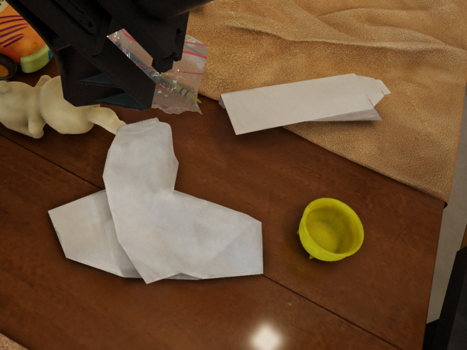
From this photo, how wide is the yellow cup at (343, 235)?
2.4 in wide.
